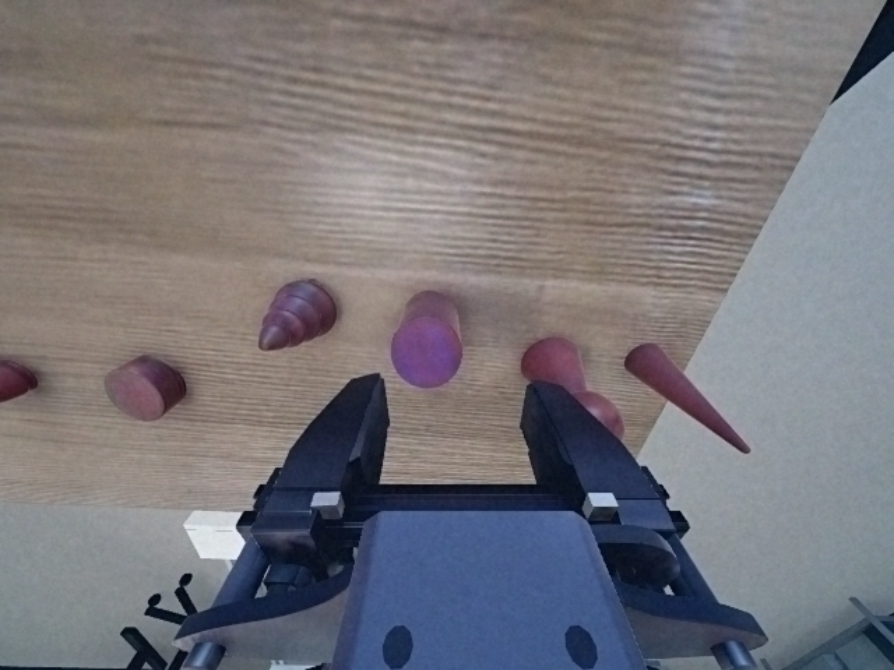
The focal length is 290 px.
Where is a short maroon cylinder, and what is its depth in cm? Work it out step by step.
Pixel: (155, 395)
Opposite edges: (126, 363), (166, 412)
Size in the image = sqrt((166 - 126)^2 + (412 - 363)^2) = 63 px
Real size ≈ 3.7 cm
Distance = focal length * real size / size in the image = 290 * 3.7 / 63 = 17.0 cm
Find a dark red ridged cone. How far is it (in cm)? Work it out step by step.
Pixel: (305, 313)
Opposite edges: (261, 326), (332, 298)
Size in the image = sqrt((332 - 261)^2 + (326 - 298)^2) = 76 px
Real size ≈ 4.0 cm
Distance = focal length * real size / size in the image = 290 * 4.0 / 76 = 15.3 cm
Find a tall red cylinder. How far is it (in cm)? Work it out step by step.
Pixel: (435, 365)
Opposite edges: (426, 290), (426, 387)
Size in the image = 387 - 290 = 97 px
Real size ≈ 5.4 cm
Distance = focal length * real size / size in the image = 290 * 5.4 / 97 = 16.1 cm
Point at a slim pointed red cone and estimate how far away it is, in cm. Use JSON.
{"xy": [643, 358], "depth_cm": 18.1}
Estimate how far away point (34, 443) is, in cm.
22.2
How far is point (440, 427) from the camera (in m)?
0.219
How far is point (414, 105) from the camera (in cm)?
13.1
